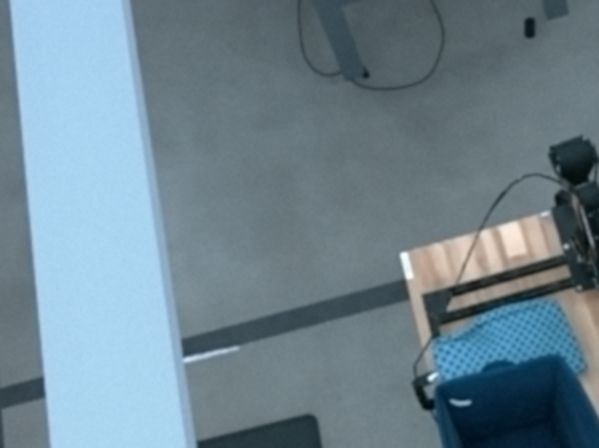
**Question:** Give the 3D distance separating the spot at pixel (313,173) and the spot at pixel (311,290).
a. 1.3 ft
b. 2.0 ft
**Answer:** a. 1.3 ft

**Question:** Give the 3D distance separating the spot at pixel (372,106) and the spot at pixel (324,101).
a. 1.2 ft
b. 0.5 ft
c. 0.8 ft
**Answer:** b. 0.5 ft

**Question:** Give the 3D distance separating the spot at pixel (375,104) and the spot at pixel (321,436).
a. 1.1 ft
b. 2.0 ft
c. 3.6 ft
**Answer:** c. 3.6 ft

**Question:** Camera-to-spot at pixel (372,106) range?
a. 13.9 ft
b. 24.2 ft
c. 4.6 ft
d. 8.0 ft
**Answer:** a. 13.9 ft

**Question:** Say the depth of the spot at pixel (375,104).
a. 13.9 ft
b. 26.4 ft
**Answer:** a. 13.9 ft

**Question:** From this vantage point, how far off is the spot at pixel (324,101)?
a. 14.1 ft
b. 45.2 ft
c. 7.9 ft
d. 25.2 ft
**Answer:** a. 14.1 ft

**Question:** Report the depth value at the spot at pixel (321,436).
a. 44.5 ft
b. 23.5 ft
c. 84.4 ft
d. 12.4 ft
**Answer:** d. 12.4 ft

**Question:** Need depth of the spot at pixel (308,429) from the camera.
a. 3.9 ft
b. 12.4 ft
c. 8.4 ft
d. 5.8 ft
**Answer:** b. 12.4 ft

